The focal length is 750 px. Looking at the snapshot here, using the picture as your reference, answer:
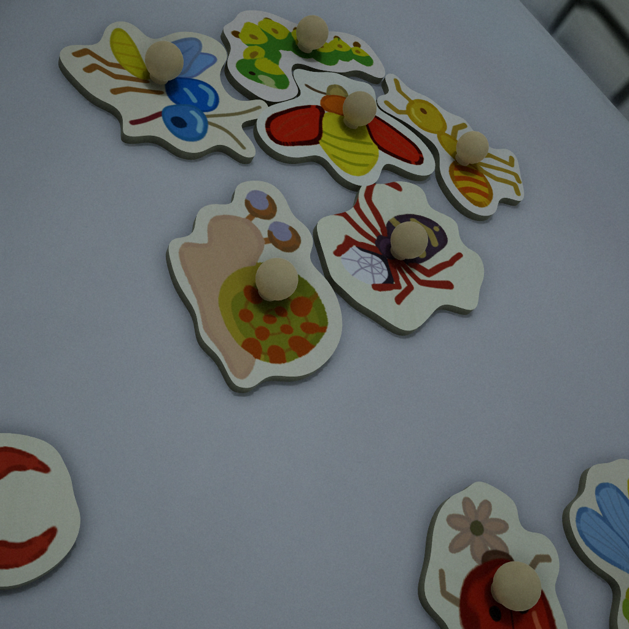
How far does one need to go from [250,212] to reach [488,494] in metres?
0.11

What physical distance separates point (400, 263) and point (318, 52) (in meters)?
0.10

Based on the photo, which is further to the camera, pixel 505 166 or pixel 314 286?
pixel 505 166

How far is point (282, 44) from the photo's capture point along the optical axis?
28.5cm

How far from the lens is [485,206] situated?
286 millimetres

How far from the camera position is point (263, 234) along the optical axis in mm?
232

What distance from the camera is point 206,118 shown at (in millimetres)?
248

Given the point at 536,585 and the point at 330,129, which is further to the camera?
the point at 330,129

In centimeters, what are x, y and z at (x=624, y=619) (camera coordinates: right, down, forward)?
(8.9, 8.7, 21.4)

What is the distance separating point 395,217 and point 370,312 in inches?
1.72

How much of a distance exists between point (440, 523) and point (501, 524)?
0.81 inches

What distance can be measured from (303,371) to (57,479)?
73 mm

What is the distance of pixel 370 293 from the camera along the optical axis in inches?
9.36

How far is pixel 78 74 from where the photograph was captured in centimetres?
23.4

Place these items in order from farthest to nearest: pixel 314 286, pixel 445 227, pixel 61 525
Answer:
pixel 445 227 → pixel 314 286 → pixel 61 525

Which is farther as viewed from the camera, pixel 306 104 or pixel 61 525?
pixel 306 104

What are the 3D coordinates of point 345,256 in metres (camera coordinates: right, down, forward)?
(0.010, -0.019, 0.242)

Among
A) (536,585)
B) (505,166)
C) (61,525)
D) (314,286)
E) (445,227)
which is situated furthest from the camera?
(505,166)

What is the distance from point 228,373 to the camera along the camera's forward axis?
202 mm

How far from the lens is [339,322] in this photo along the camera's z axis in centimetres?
22.6

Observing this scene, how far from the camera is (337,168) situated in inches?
10.30

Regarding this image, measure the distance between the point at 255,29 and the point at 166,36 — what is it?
0.04 metres

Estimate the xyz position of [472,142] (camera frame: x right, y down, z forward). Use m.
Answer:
(0.060, -0.065, 0.283)
